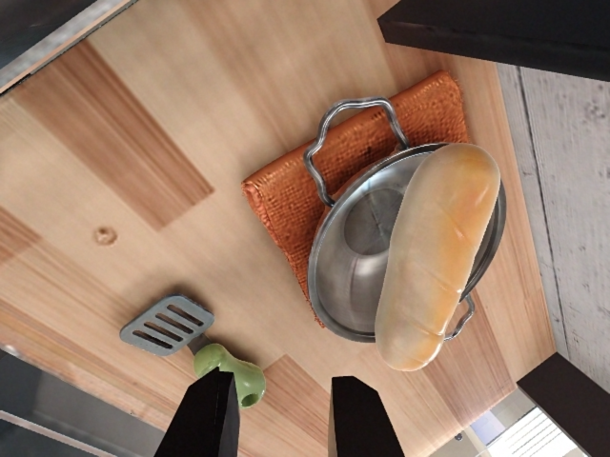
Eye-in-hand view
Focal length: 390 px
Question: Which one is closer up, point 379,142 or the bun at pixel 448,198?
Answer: The bun at pixel 448,198.

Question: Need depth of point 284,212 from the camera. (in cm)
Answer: Around 16.7 cm.

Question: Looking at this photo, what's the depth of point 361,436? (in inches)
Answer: Around 3.2 in.

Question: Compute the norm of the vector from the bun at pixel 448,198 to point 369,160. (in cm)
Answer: Around 4.9 cm.

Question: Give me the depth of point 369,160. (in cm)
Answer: Around 17.0 cm.

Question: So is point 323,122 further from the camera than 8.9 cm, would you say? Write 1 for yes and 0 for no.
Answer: 1

